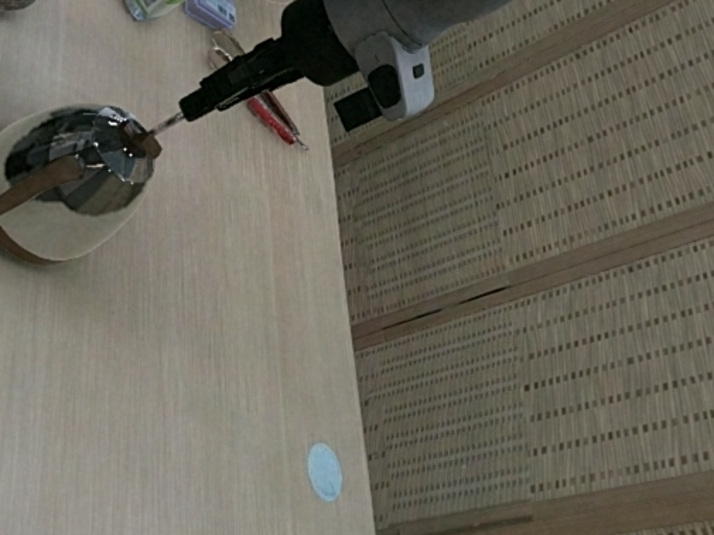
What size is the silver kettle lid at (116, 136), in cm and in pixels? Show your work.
True size ~ 7.7 cm
Edge pixels: (96, 116), (152, 172)
Size in pixels = sqrt((152 - 96)**2 + (172 - 116)**2) = 79 px
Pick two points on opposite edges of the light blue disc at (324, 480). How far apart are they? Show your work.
True size ~ 7.4 cm
Edge pixels: (324, 444), (324, 501)
Size in pixels = 501 - 444 = 57 px
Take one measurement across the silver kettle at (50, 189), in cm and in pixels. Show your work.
True size ~ 14.6 cm
Edge pixels: (12, 124), (87, 252)
Size in pixels = sqrt((87 - 12)**2 + (252 - 124)**2) = 148 px
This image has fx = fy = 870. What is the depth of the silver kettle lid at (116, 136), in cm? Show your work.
Depth = focal length * true size / size in pixels = 870 * 7.7 / 79 = 84.8 cm
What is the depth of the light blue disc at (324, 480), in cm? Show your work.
Depth = focal length * true size / size in pixels = 870 * 7.4 / 57 = 112.9 cm
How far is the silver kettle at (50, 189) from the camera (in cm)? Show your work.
Depth = focal length * true size / size in pixels = 870 * 14.6 / 148 = 85.8 cm
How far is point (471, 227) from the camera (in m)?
1.844
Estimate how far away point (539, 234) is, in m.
1.728
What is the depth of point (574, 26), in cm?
184.3
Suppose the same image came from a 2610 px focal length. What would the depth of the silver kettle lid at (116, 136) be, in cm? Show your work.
Depth = focal length * true size / size in pixels = 2610 * 7.7 / 79 = 254.4 cm
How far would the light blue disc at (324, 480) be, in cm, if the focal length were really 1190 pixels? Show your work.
Depth = focal length * true size / size in pixels = 1190 * 7.4 / 57 = 154.5 cm
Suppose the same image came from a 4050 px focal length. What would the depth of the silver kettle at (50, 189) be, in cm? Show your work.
Depth = focal length * true size / size in pixels = 4050 * 14.6 / 148 = 399.5 cm
